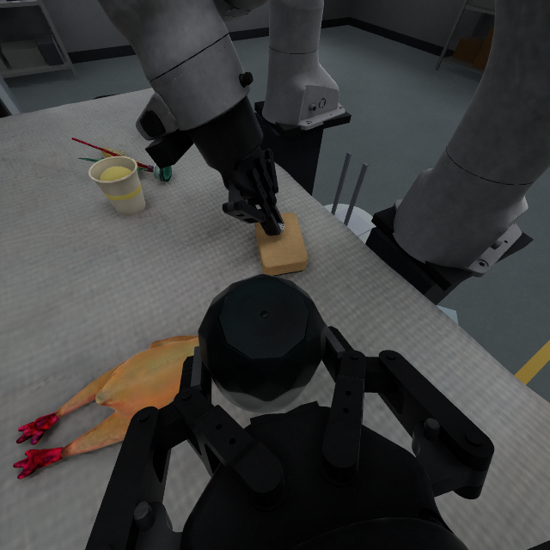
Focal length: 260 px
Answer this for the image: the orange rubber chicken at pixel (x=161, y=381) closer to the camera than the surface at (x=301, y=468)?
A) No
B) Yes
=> A
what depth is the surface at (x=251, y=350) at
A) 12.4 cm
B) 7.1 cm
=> A
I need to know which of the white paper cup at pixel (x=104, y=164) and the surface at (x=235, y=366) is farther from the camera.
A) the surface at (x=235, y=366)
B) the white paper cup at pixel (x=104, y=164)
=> B
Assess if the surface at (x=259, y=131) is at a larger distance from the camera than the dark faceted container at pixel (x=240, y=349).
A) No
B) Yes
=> B
